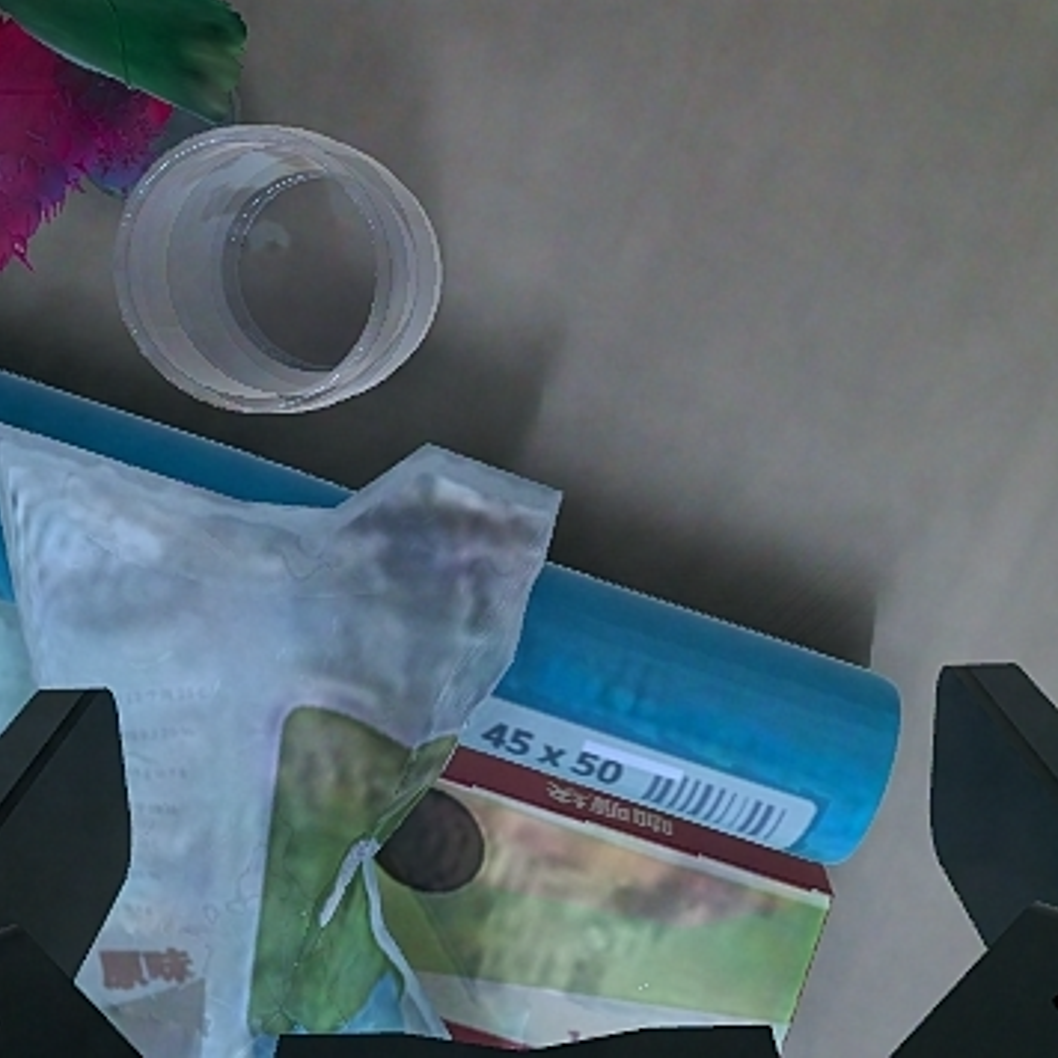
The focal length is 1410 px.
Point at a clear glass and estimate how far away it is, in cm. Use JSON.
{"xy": [289, 325], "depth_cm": 30.2}
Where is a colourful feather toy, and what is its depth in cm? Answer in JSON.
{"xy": [31, 93], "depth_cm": 25.5}
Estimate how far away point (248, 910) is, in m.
0.266
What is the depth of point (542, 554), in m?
0.276
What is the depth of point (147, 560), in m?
0.267
